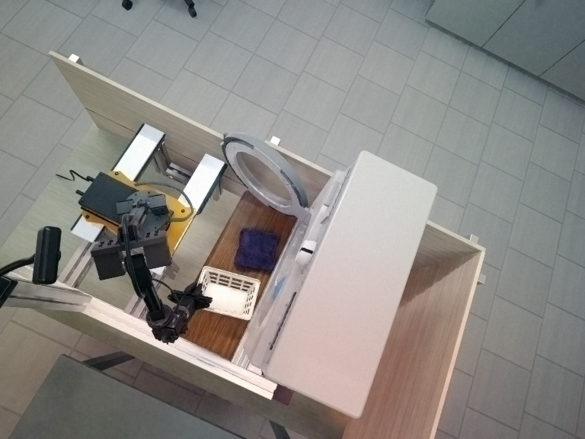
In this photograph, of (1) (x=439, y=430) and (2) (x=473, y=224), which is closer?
(1) (x=439, y=430)

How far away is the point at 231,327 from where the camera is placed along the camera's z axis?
37.43 inches

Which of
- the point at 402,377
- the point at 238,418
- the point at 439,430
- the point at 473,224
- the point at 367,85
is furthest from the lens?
the point at 367,85

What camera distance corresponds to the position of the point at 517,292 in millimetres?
2073

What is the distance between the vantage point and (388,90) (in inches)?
90.46

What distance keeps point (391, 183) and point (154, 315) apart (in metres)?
0.47

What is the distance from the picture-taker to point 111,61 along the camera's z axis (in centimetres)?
204.1

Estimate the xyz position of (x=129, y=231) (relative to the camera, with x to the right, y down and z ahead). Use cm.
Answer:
(-23.9, 1.7, 53.8)

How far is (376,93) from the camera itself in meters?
2.28

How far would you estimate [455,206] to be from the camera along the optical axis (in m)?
2.16

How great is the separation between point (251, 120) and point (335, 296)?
1.72m

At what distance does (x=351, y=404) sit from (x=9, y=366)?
1733 mm

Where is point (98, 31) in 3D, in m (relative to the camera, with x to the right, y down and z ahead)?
(-1.093, -1.058, 2.077)

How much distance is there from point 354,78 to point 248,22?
28.89 inches

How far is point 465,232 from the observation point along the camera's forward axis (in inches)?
83.47

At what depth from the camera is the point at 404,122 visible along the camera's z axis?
225.4 centimetres

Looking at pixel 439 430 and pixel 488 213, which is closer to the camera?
pixel 439 430

